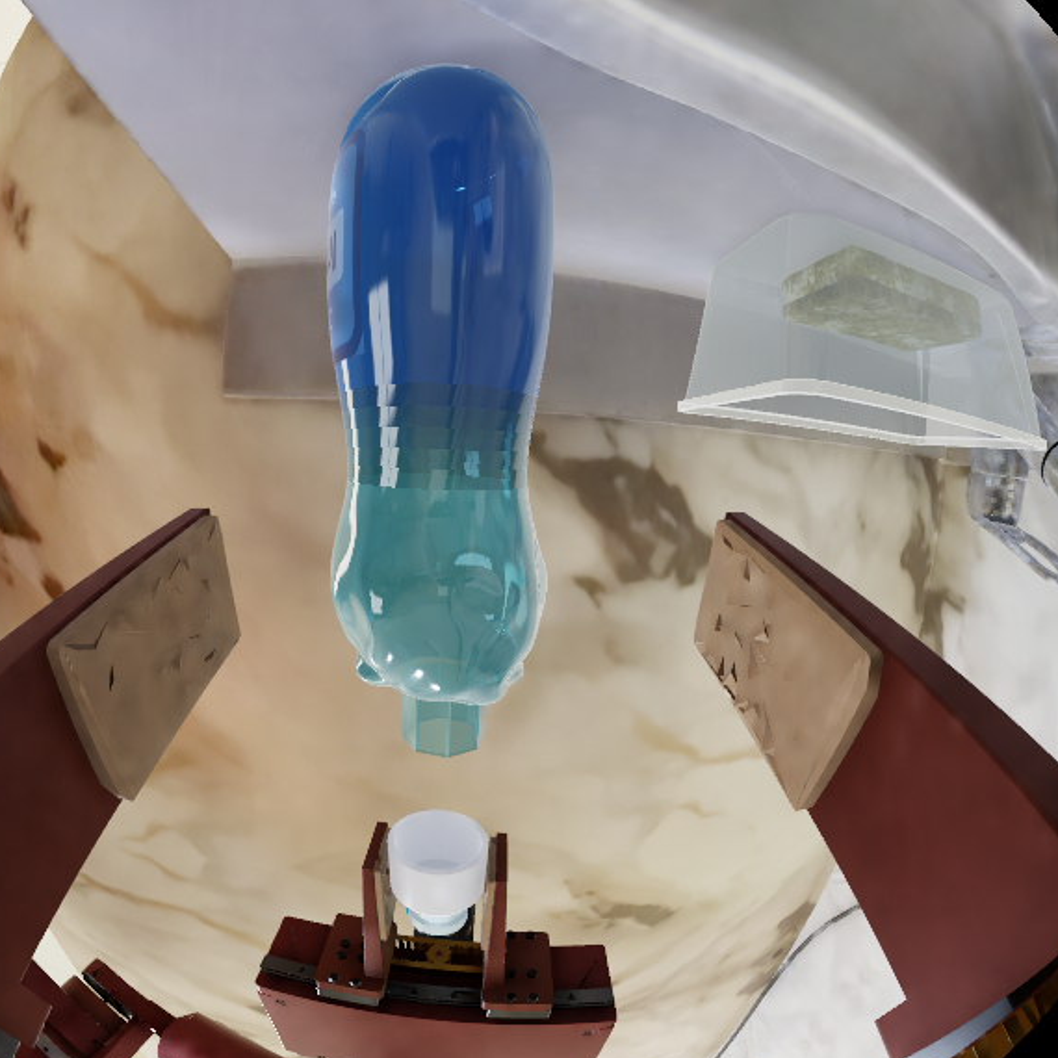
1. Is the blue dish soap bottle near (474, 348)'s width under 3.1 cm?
no
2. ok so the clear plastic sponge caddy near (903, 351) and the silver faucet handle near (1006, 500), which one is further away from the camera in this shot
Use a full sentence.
Of the clear plastic sponge caddy near (903, 351) and the silver faucet handle near (1006, 500), the one farther from the camera is the silver faucet handle.
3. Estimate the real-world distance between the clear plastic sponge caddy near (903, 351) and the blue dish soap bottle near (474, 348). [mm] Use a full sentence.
The distance from the clear plastic sponge caddy near (903, 351) to the blue dish soap bottle near (474, 348) is 160 mm.
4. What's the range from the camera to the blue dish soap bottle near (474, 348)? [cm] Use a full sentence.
Measured from the camera, the blue dish soap bottle near (474, 348) is 10.0 cm away.
